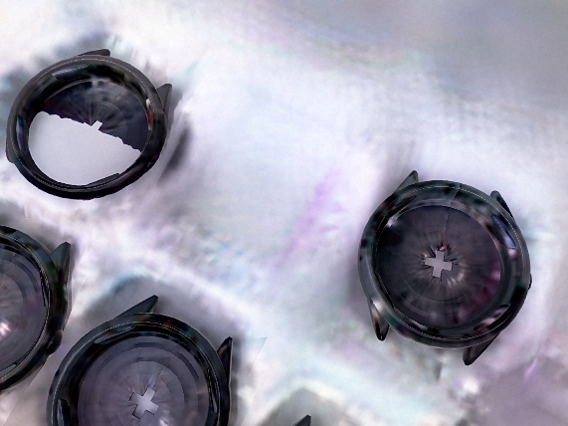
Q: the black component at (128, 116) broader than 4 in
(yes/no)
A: No.
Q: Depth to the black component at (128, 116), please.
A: Its depth is about 6.0 in.
